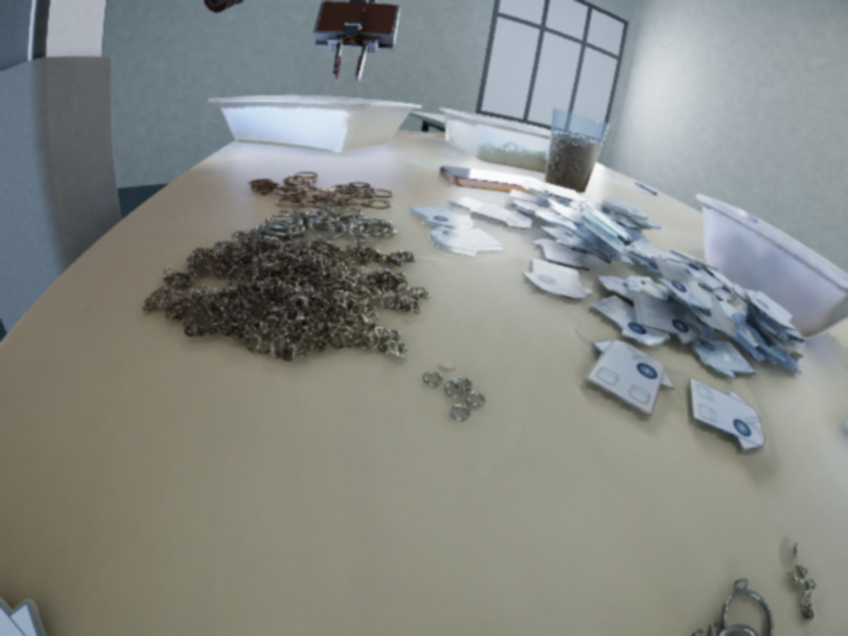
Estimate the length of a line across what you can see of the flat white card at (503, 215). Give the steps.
Actual size ≈ 5.1 cm
Opposite edges: (478, 209), (531, 223)
Size in the image = √((531 - 478)² + (223 - 209)²) = 55 px
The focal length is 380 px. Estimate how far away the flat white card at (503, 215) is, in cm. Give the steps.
Depth = focal length · actual size / size in the image = 380 · 5.1 / 55 = 35.2 cm
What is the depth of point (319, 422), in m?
0.122
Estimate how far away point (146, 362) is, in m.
0.128
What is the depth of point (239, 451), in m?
0.106
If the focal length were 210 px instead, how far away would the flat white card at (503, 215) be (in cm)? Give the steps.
Depth = focal length · actual size / size in the image = 210 · 5.1 / 55 = 19.5 cm
